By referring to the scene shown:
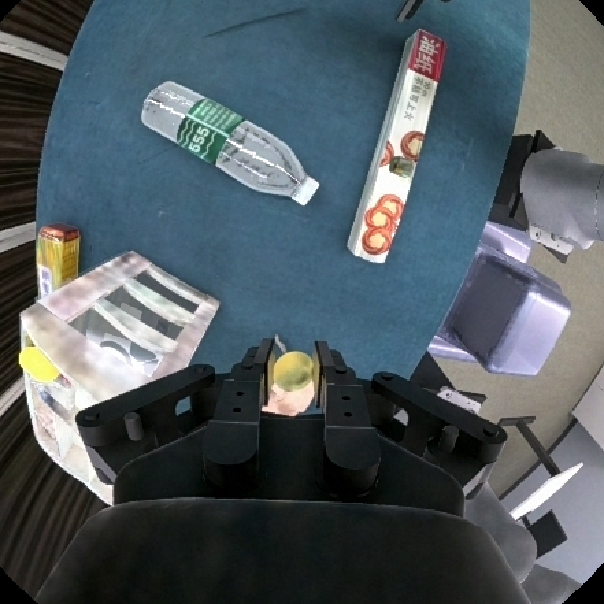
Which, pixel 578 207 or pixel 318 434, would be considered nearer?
pixel 318 434

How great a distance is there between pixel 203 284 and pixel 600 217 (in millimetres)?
542

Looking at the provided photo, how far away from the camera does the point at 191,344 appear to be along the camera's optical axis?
269 mm

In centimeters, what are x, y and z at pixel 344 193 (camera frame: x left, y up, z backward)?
(-5.3, 13.4, -32.5)

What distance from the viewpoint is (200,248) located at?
342 millimetres

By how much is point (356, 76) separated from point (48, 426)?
55.2cm

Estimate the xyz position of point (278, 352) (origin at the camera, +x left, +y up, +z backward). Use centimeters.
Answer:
(3.5, -7.6, -41.6)

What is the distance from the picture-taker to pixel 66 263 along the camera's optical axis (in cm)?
29.3

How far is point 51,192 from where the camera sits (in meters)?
0.28

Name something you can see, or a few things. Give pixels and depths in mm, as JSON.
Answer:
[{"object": "yellow rounded toy", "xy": [33, 356], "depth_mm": 147}, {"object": "clear water bottle", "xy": [221, 144], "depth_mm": 237}]

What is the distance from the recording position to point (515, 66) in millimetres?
234

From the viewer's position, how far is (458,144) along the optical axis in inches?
11.76

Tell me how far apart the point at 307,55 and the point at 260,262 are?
0.910 feet

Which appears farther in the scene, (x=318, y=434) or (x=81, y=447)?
(x=81, y=447)

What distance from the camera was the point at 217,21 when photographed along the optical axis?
0.21m

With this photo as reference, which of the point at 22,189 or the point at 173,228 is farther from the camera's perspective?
the point at 22,189

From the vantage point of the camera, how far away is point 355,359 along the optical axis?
431 mm

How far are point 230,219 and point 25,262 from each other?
26.90 inches
